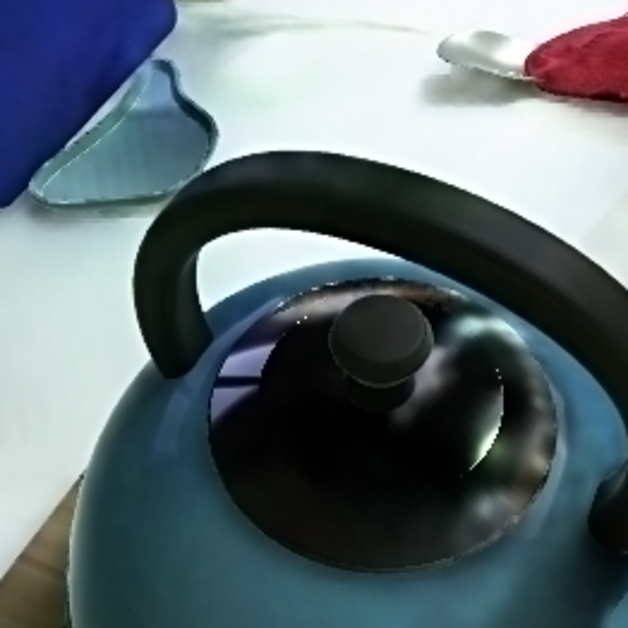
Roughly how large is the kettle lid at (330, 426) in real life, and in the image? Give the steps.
Physical size ~ 10.0 cm
Opposite edges: (206, 426), (558, 426)
Size in the image = 558 - 206 = 352 px
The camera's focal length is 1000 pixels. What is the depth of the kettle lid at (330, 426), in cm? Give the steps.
Distance from the camera = focal length * physical size / size in the image = 1000 * 10.0 / 352 = 28.4 cm
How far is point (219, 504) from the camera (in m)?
0.276
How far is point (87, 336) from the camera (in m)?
0.532
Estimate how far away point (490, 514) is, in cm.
26.4
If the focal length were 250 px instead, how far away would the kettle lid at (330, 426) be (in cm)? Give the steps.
Distance from the camera = focal length * physical size / size in the image = 250 * 10.0 / 352 = 7.1 cm
